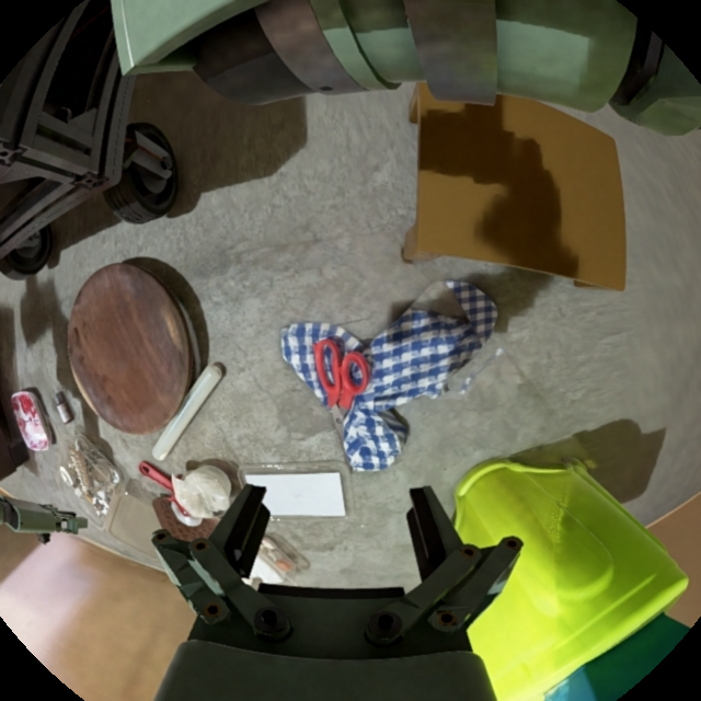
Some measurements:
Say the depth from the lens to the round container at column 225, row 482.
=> 44.4 centimetres.
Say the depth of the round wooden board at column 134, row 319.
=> 36.9 centimetres.
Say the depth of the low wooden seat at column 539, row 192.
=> 29.8 centimetres.
